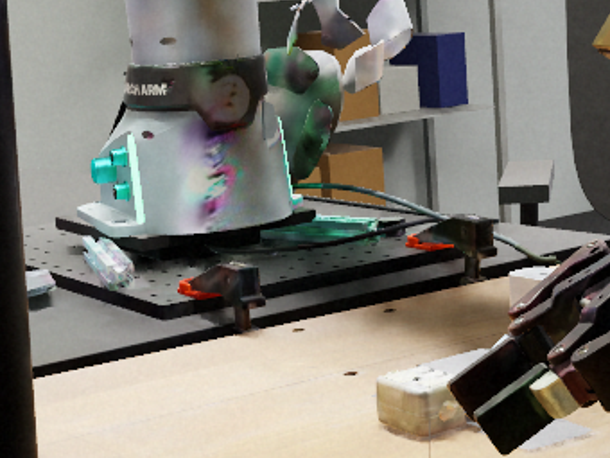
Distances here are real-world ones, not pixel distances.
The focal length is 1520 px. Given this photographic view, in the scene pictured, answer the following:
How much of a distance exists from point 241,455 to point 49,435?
130mm

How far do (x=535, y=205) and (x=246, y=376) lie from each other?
131.3cm

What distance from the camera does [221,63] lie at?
49.36 inches

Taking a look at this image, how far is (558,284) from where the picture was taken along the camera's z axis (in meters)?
0.682

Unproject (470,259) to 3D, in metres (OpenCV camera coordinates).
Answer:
(0.134, 0.025, 1.220)

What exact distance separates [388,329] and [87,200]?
79.0 centimetres

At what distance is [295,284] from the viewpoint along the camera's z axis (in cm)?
119.4

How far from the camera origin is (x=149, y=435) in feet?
2.838

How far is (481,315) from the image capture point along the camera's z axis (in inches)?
43.08

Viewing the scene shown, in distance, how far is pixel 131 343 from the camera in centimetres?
107.0

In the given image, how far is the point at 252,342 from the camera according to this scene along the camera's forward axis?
1065 mm

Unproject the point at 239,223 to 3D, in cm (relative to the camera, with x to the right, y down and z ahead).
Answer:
(-5.4, -0.4, 126.5)

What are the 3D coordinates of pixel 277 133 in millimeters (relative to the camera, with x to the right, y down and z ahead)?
(-24, -83, 1327)

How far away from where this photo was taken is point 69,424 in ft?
2.947

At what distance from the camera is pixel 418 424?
81.7cm
